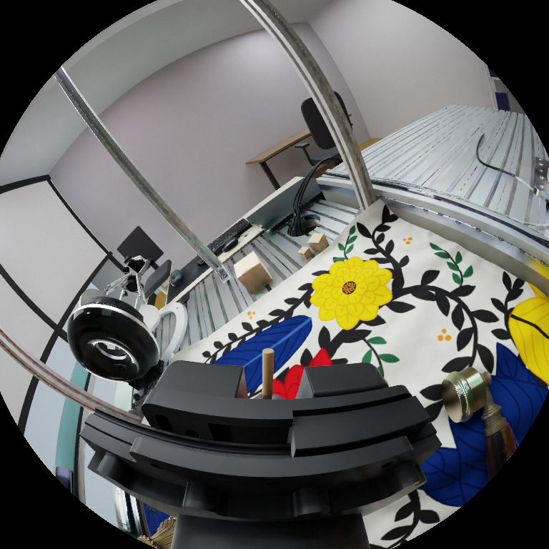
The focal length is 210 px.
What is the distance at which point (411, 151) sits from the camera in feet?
1.335

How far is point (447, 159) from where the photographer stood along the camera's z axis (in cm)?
30.8

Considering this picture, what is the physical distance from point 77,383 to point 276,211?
5.135 ft

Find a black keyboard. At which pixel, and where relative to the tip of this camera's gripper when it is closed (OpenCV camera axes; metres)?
[241, 229], offset (-0.110, -0.255, 0.576)

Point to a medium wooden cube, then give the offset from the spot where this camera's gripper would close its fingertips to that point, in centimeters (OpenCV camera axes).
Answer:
[316,239], offset (9.4, -16.7, 28.8)

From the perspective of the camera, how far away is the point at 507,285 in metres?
0.161

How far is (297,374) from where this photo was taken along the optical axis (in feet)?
0.901

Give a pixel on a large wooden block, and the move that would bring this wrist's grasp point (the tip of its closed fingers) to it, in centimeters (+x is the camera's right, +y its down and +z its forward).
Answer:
[244,271], offset (-5.8, -10.1, 29.3)

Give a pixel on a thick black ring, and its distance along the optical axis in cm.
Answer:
(134,354), 34.5 cm

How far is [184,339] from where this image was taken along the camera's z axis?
18.77 inches

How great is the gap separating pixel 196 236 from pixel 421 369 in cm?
54.8

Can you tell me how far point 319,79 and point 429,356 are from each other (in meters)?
0.450

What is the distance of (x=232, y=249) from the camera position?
2.210 ft

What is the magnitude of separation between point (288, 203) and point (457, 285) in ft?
1.825

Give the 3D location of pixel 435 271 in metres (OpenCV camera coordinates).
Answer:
(0.256, -0.004, 0.257)

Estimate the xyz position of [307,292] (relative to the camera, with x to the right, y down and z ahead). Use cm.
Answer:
(6.1, 3.2, 37.6)

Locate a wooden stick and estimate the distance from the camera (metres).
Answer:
[267, 354], 0.127 metres

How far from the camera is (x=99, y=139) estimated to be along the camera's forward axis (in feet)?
0.950

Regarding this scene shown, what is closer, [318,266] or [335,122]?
[335,122]

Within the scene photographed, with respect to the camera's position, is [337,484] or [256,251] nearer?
[337,484]

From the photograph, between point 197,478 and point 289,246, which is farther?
point 289,246

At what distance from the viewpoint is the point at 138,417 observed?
0.346 metres
